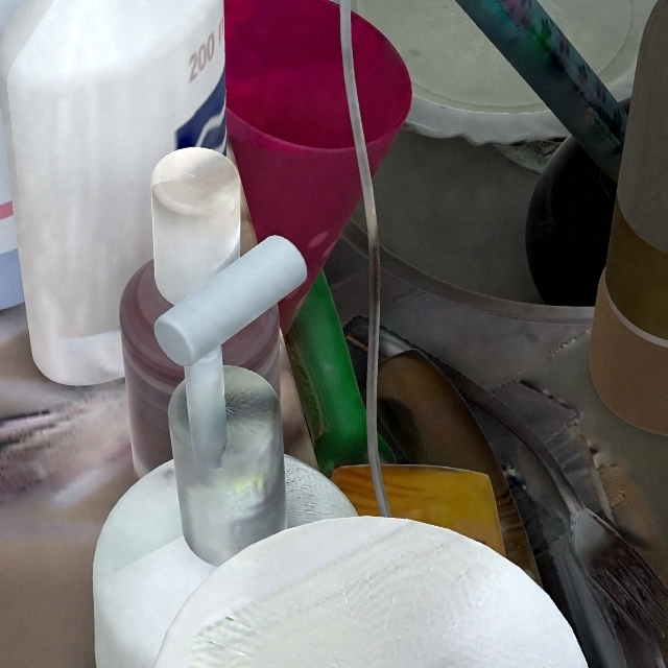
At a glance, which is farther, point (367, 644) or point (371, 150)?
point (371, 150)

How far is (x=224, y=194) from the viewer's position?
58.2 centimetres

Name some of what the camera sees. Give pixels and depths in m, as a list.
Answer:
- metal fork (595, 557): 0.990 m

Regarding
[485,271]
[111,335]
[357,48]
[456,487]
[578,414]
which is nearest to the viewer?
[111,335]

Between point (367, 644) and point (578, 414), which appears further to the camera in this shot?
point (578, 414)

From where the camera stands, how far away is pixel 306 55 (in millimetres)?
977

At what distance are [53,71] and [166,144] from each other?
0.149ft

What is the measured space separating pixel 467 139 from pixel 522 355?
8.14 inches

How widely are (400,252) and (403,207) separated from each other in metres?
0.029

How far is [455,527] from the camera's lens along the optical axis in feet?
2.934

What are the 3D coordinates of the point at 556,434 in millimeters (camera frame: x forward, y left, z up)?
(1025, -88, -40)

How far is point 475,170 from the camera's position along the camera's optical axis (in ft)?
4.133

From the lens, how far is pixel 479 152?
126.8 centimetres

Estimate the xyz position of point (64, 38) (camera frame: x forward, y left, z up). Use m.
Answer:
(0.597, 0.062, 0.068)

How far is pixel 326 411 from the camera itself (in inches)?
39.33

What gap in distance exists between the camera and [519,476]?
1014 mm

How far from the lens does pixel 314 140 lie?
999 millimetres
